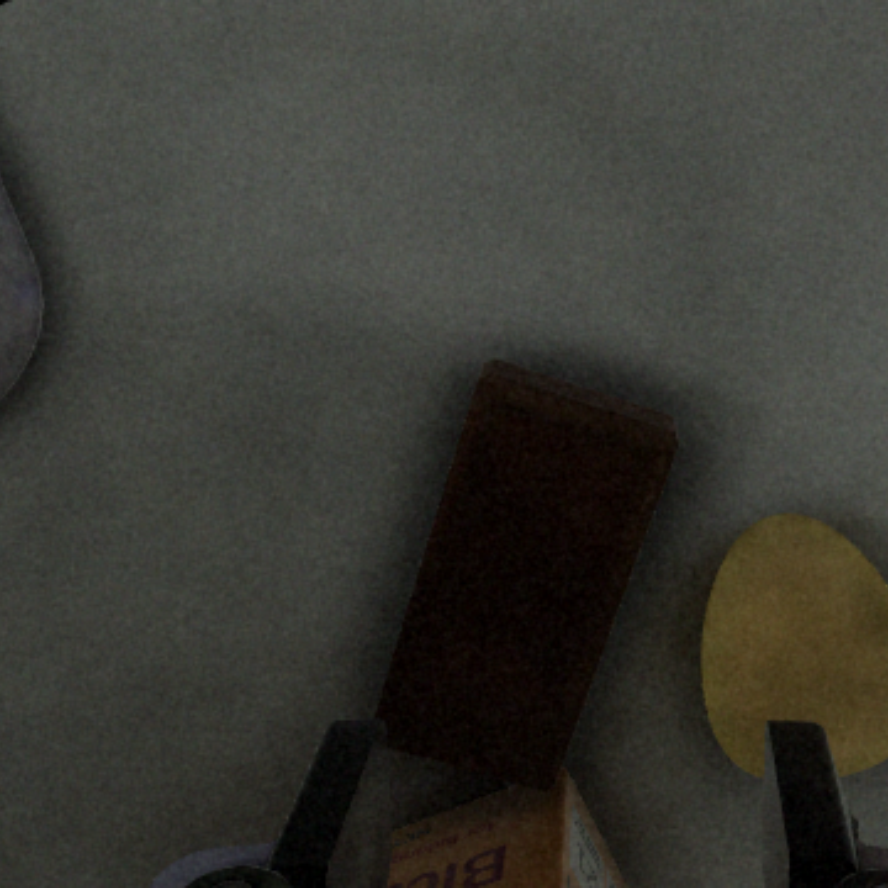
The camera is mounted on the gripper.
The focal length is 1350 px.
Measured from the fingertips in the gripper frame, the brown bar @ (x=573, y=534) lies 2 mm left, 18 mm up and 45 mm forward.
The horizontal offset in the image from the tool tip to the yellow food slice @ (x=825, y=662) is 39 mm right.
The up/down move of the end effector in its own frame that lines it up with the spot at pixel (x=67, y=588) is 5 mm up.
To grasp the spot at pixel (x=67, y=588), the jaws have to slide left.
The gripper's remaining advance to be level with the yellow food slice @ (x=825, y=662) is 48 mm.
